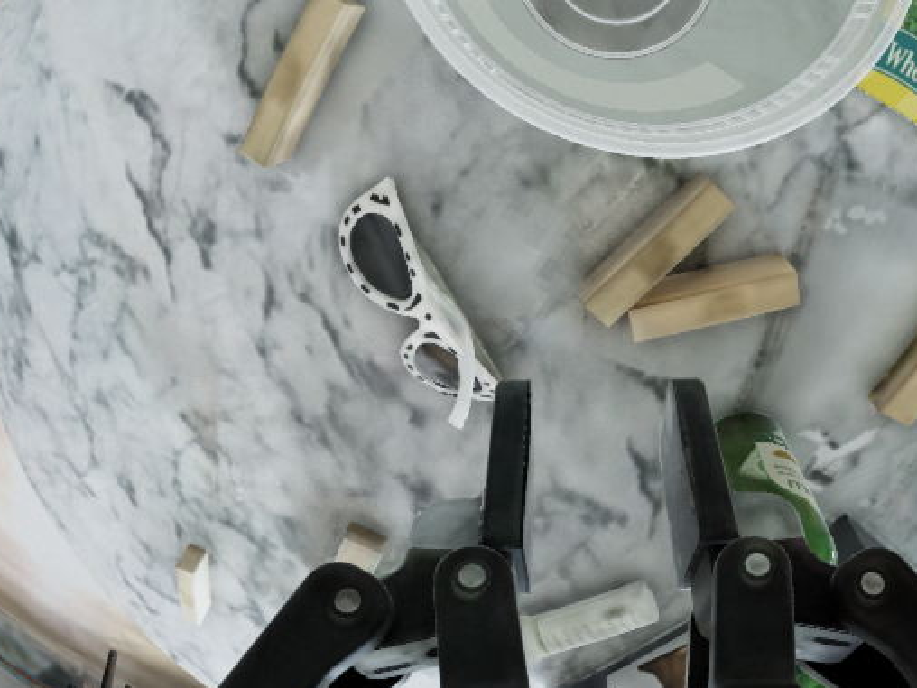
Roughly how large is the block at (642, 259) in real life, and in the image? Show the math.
Real span ≈ 7.2 cm
Edges: (590, 310), (718, 188)
Apparent span = √((718 - 590)² + (310 - 188)²) = 177 px
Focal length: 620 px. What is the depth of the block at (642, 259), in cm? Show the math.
Distance from the camera = focal length × real span / apparent span = 620 × 7.2 / 177 = 25.2 cm
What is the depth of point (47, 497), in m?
0.361
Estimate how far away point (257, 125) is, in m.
0.231
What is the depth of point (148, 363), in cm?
30.6
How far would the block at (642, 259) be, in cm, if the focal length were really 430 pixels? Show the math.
Distance from the camera = focal length × real span / apparent span = 430 × 7.2 / 177 = 17.5 cm
